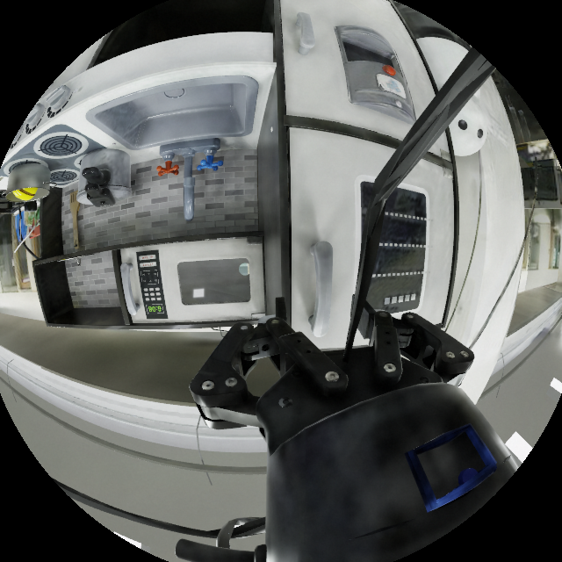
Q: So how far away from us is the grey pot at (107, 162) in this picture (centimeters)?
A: Depth: 25.3 cm.
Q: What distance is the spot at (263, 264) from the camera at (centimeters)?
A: Approximately 36.0 cm.
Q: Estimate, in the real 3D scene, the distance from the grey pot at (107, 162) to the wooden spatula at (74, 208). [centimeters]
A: It comes to 24.5 cm.
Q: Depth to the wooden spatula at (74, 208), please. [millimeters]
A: Maybe 338 mm.
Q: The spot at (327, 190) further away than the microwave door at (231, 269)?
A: No
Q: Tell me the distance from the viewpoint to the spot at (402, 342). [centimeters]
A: Its depth is about 11.8 cm.
